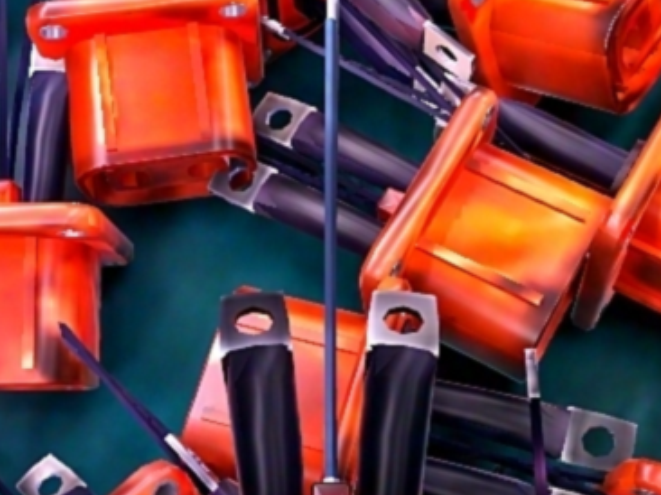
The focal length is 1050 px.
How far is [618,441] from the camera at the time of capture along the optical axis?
0.161 m

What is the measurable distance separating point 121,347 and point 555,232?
0.267 ft

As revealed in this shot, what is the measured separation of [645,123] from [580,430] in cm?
7.6

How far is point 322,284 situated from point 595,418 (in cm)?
5.8

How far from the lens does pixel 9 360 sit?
6.51 inches

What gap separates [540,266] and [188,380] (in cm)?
6.8

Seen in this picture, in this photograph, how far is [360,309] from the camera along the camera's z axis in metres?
0.196

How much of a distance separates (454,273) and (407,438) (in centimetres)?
5.0

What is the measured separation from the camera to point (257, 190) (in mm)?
188

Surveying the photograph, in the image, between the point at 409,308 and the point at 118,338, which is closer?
the point at 409,308

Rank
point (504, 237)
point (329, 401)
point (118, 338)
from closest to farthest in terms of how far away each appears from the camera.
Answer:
1. point (329, 401)
2. point (504, 237)
3. point (118, 338)

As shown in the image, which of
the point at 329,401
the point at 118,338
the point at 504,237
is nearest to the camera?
the point at 329,401

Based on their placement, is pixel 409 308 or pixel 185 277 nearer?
pixel 409 308

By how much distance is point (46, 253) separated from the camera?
169 mm

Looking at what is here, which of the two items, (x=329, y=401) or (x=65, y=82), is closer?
(x=329, y=401)

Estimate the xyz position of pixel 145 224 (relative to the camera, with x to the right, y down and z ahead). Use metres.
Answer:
(-0.036, -0.004, 0.203)

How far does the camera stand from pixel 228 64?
18.5cm

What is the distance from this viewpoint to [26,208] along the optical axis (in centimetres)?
16.2

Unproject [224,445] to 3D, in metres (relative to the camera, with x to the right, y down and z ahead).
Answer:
(-0.016, 0.030, 0.157)

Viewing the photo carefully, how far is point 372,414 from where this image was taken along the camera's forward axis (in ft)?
0.396

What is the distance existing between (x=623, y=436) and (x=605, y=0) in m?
0.071

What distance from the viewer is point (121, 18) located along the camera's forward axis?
7.02 inches

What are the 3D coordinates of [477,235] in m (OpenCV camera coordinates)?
(0.023, -0.002, 0.167)
